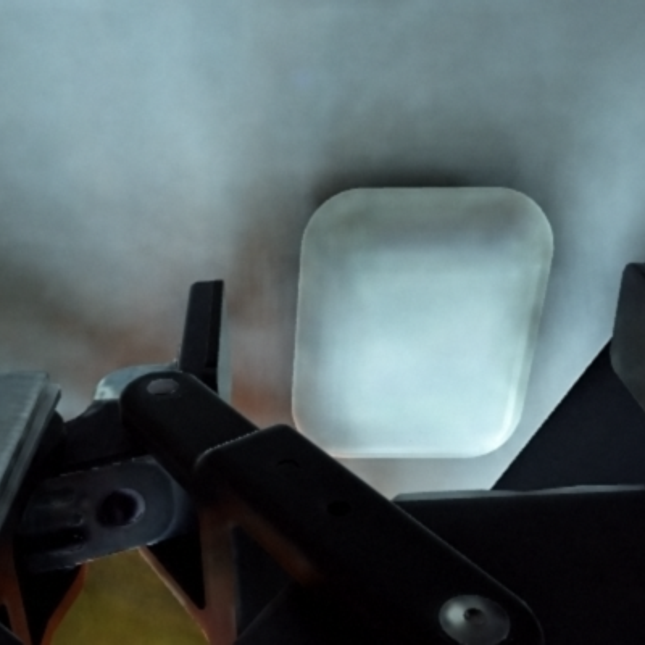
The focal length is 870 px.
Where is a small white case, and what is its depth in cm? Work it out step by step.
Position in the image: (460, 303)
Opposite edges: (422, 187), (422, 457)
Apparent size = 457 - 187 = 270 px
Actual size ~ 5.0 cm
Distance = focal length * actual size / apparent size = 870 * 5.0 / 270 = 16.1 cm
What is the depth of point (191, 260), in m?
0.170
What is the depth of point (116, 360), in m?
0.180
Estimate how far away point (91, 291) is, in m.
0.173
